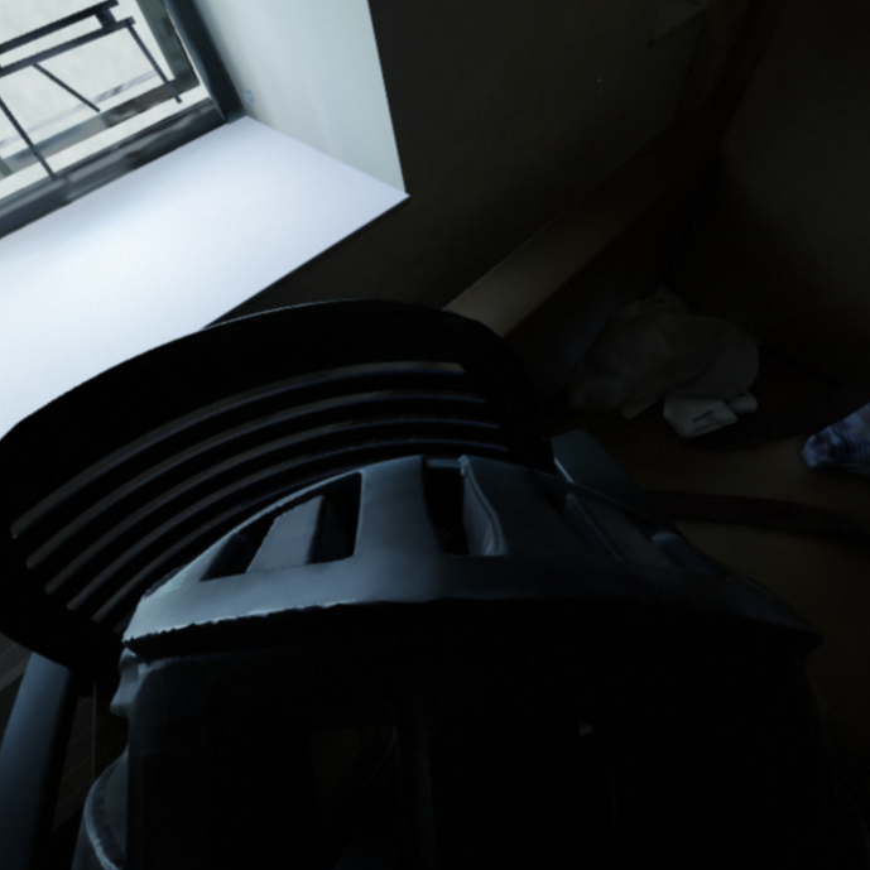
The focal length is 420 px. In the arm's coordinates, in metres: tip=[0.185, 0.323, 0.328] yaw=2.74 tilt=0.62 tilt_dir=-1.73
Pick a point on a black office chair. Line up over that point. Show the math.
Black office chair: pixel (134, 383)
Spot straight below the gripper: (497, 709)
Gap right in the picture: about -0.236 m
Gap up in the picture: about 0.207 m
Picture right, in the arm's axes = (cos(yaw), sin(yaw)) = (cos(2.74), sin(2.74)) = (-0.920, 0.391)
Picture up, in the arm's axes = (-sin(yaw), cos(yaw)) = (-0.391, -0.920)
Move = gap right * picture right + gap up * picture up = -0.236 * (-0.920, 0.391) + 0.207 * (-0.391, -0.920) = (0.136, -0.283) m
Target = tip + move = (0.185, 0.323) + (0.136, -0.283) = (0.321, 0.040) m
Distance to move = sqrt(0.136^2 + (-0.283)^2) = 0.314 m
Lined up before the move (within 0.02 m)? 0.314 >= 0.02, so no
